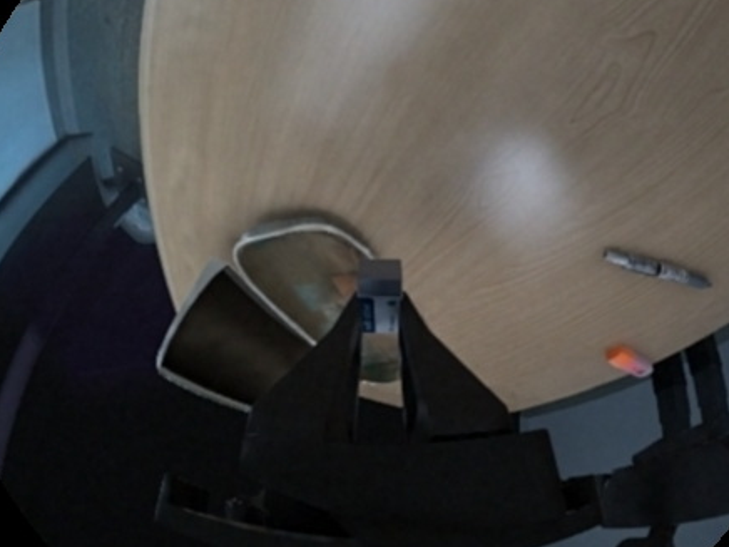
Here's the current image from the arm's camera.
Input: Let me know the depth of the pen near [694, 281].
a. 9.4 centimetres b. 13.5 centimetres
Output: b
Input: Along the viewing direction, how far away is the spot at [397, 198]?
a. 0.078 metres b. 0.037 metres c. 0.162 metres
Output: c
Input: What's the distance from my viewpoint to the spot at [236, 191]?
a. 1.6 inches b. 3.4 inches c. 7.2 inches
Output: c
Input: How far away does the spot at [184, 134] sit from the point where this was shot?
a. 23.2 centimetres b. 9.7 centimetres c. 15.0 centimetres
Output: c
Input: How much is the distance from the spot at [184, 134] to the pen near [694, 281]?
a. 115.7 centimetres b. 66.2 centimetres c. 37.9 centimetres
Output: c
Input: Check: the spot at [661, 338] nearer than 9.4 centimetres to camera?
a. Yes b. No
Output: b
